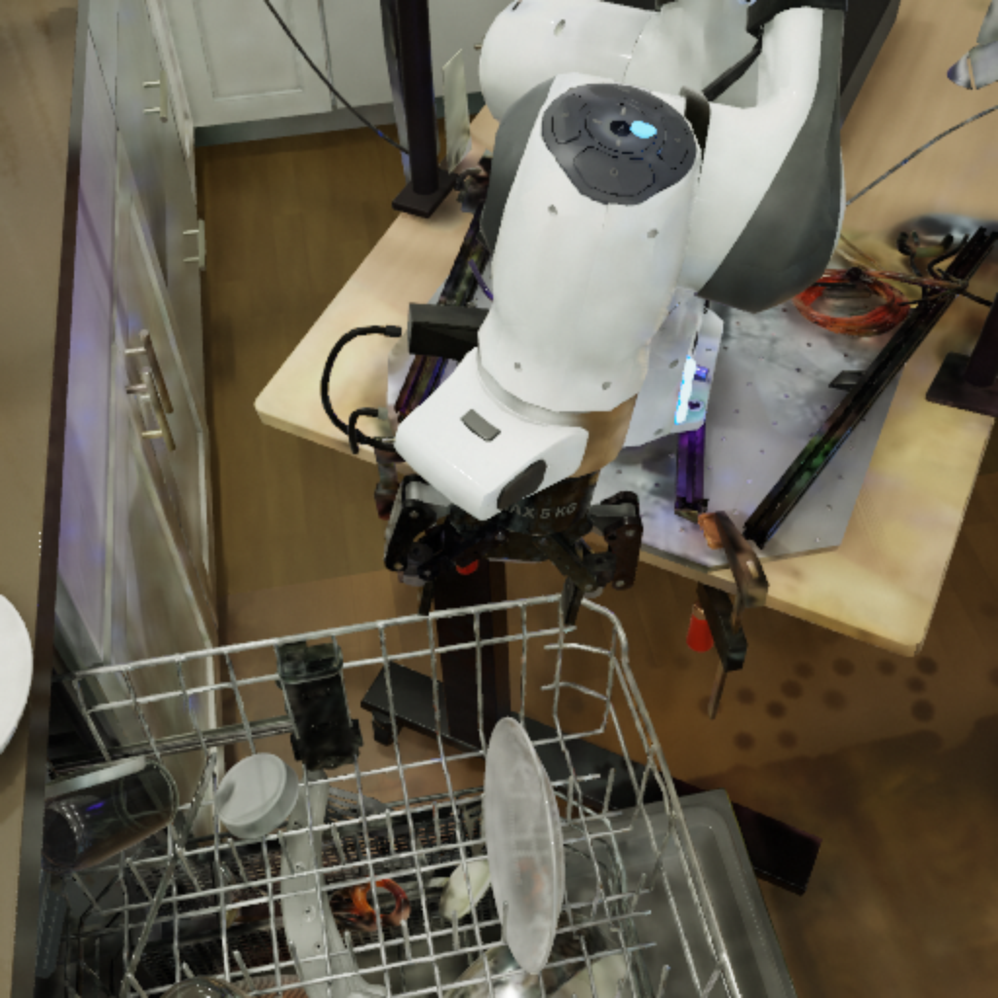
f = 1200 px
Of the white plate at pixel 535,915 and the cabinet door at pixel 153,554, the lower depth value goes to the white plate.
As far as I can tell, the small white round container at pixel 266,786 is 106.0 centimeters from the camera.
The span of the small white round container at pixel 266,786 from edge to edge is 7.4 centimeters.
